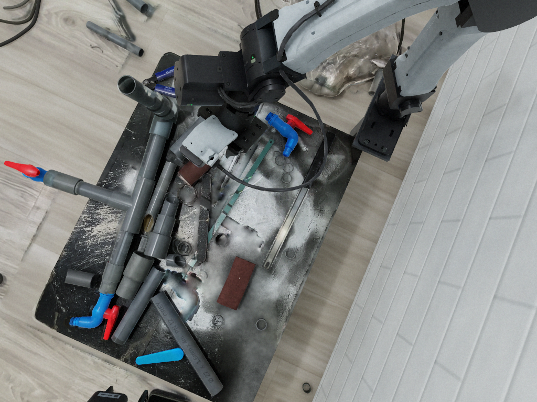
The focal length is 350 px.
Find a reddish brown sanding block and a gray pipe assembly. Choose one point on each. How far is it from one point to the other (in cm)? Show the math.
Reddish brown sanding block: pixel (240, 275), depth ≈ 66.6 cm
Gray pipe assembly: pixel (170, 206), depth ≈ 66.6 cm
Offset in the image plane ≈ 18.9 cm
Depth offset = 66.6 - 66.6 = 0.0 cm
Straight-line distance = sqrt(offset in the image plane^2 + depth offset^2) = sqrt(18.9^2 + 0.0^2) = 18.9 cm
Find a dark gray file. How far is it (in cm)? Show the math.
Position in the image: (205, 201)
Edges: (201, 262), (207, 173)
Span in the image = sqrt((207 - 201)^2 + (262 - 173)^2) = 89 px
True span ≈ 17.8 cm
Distance = focal length * true span / span in the image = 350 * 17.8 / 89 = 70.0 cm
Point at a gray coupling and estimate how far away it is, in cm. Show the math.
Position in the image: (138, 265)
Edges: (123, 271), (144, 281)
Span in the image = sqrt((144 - 123)^2 + (281 - 271)^2) = 23 px
True span ≈ 4.2 cm
Distance = focal length * true span / span in the image = 350 * 4.2 / 23 = 63.9 cm
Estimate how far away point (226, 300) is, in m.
0.662
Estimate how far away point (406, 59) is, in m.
0.508
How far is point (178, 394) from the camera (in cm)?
91.0
